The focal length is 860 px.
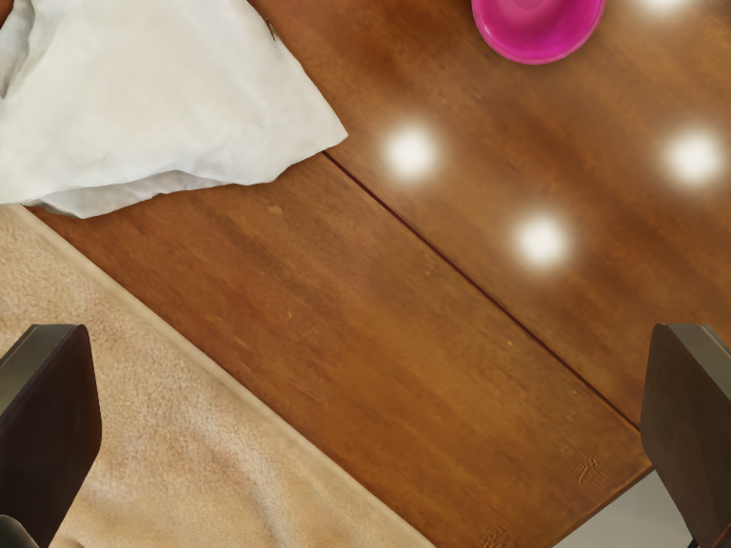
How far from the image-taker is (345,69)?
1.427 feet

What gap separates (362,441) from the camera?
52.5 cm

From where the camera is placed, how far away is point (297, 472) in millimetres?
520

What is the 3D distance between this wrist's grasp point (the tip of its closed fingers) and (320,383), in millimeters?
368

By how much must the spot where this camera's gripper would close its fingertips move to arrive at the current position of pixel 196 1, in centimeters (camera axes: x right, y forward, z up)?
(-8.0, 25.9, 14.0)

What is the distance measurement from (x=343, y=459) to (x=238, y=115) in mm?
226

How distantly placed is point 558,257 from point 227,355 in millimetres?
196

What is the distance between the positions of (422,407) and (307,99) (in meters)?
0.195

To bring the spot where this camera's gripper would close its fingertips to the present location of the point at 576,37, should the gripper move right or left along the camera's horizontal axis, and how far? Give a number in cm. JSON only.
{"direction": "right", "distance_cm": 9.6}

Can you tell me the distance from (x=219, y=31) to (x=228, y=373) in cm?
19.9

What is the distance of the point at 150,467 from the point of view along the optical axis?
1.713ft

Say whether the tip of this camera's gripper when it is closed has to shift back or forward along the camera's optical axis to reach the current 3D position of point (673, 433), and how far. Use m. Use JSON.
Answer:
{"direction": "back", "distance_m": 0.024}

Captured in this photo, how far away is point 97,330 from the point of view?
48.9 centimetres

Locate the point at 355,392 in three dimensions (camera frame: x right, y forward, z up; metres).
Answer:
(-0.006, 0.511, -0.070)

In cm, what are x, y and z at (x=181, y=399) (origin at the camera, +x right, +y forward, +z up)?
(-10.7, 50.4, -7.3)

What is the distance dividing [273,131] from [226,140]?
0.079 feet

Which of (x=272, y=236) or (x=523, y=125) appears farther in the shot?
(x=272, y=236)

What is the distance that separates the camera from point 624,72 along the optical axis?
431 mm

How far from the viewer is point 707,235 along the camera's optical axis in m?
0.463

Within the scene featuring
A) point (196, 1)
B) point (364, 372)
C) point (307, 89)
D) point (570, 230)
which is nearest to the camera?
point (196, 1)

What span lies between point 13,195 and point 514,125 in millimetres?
248

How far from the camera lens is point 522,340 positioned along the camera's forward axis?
493mm

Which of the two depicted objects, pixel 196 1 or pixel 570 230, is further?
pixel 570 230

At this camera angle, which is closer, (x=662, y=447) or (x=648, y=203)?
(x=662, y=447)

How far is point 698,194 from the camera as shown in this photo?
45.4 cm

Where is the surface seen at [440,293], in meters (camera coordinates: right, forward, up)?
(0.042, 0.483, -0.011)

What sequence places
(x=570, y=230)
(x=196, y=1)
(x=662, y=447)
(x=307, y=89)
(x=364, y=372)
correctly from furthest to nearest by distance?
(x=364, y=372), (x=570, y=230), (x=307, y=89), (x=196, y=1), (x=662, y=447)
